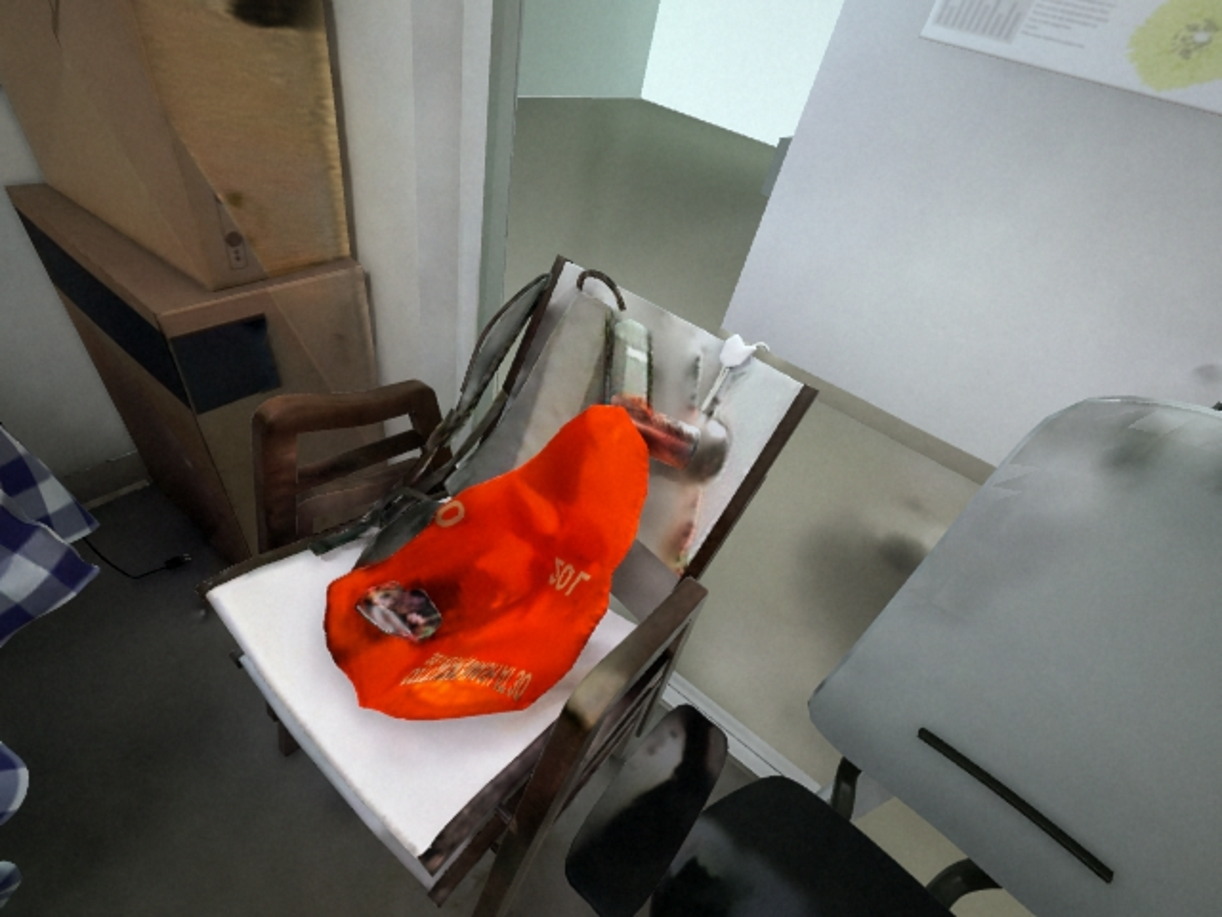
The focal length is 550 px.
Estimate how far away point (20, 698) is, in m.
1.06
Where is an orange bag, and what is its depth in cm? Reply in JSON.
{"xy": [529, 595], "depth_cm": 71.7}
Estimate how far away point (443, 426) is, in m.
0.82
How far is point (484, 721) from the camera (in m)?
0.65
